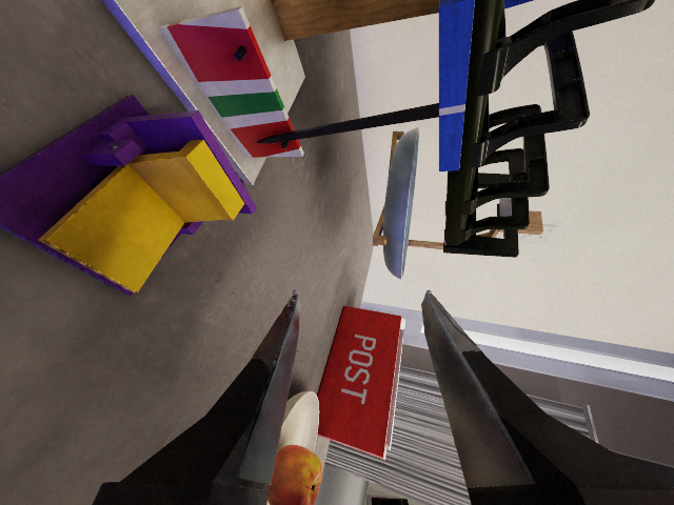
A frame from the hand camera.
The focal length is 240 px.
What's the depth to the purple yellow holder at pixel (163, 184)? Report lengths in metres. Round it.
Around 0.12 m

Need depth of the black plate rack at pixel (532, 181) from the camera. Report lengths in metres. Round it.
Around 0.20 m

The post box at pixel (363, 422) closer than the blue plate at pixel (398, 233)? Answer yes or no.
No

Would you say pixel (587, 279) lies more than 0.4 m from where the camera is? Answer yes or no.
Yes

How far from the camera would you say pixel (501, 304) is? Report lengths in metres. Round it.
Around 1.12 m

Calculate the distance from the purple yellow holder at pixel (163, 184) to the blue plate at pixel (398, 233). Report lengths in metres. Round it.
Around 0.20 m

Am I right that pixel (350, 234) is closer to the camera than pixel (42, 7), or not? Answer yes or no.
No

